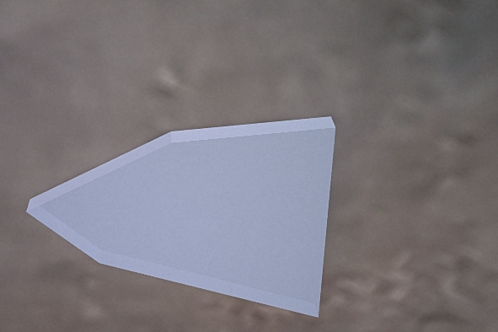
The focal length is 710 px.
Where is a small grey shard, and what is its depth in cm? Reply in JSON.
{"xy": [243, 184], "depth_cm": 15.7}
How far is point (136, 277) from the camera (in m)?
0.177
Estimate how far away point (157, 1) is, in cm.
14.2
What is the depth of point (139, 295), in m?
0.180
